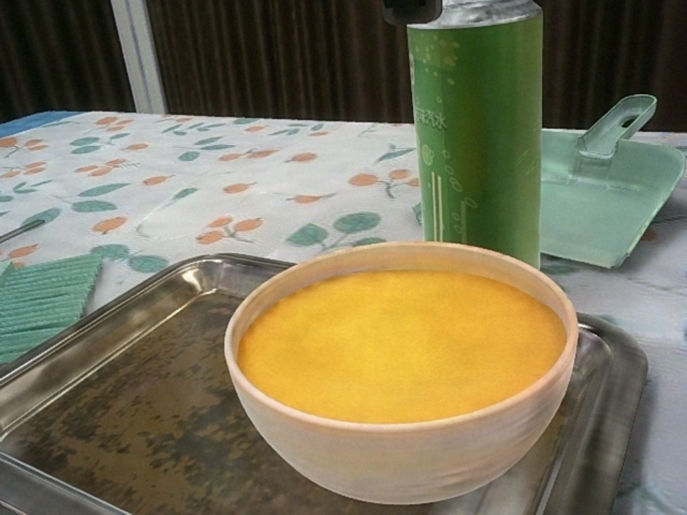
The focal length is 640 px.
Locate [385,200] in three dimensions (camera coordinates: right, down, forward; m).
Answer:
(0.031, -0.042, 0.471)

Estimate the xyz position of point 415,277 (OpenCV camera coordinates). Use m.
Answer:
(0.030, 0.008, 0.266)

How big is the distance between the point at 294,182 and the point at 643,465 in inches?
14.27

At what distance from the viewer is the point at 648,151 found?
1.371 feet

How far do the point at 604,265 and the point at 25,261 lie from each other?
371mm

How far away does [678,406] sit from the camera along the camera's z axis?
246mm

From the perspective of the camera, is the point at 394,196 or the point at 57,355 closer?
the point at 57,355

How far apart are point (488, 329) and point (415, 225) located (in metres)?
0.205

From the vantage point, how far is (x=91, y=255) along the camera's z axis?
420mm

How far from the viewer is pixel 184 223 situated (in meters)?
0.473

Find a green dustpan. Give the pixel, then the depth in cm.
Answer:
[597, 177], 44.4 cm

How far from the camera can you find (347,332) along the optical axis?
23.4cm

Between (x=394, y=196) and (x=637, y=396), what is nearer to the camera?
(x=637, y=396)

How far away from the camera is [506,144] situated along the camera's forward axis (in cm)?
28.0

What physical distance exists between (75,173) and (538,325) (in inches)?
20.94

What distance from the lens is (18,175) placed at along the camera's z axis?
0.638 m

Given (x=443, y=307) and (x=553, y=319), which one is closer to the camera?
(x=553, y=319)

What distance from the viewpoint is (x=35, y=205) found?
54.8cm
